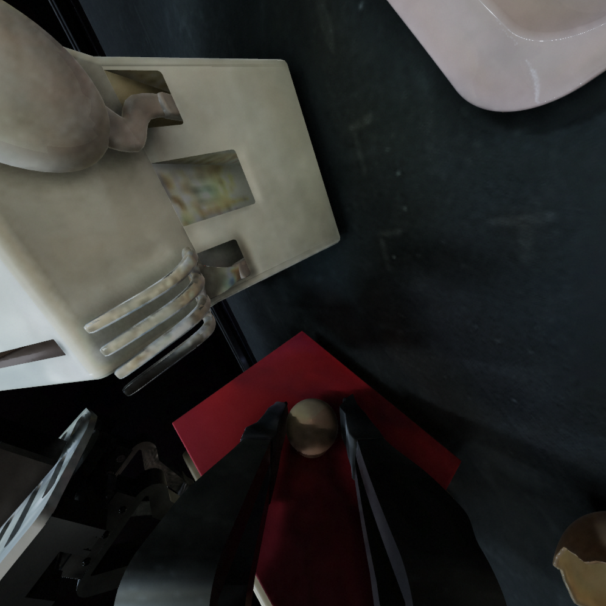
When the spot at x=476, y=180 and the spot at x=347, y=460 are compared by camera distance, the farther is the spot at x=347, y=460.
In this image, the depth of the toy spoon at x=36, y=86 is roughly 4.5 cm.
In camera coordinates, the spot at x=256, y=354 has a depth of 35.5 cm.
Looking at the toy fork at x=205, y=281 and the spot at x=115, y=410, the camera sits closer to the toy fork at x=205, y=281.
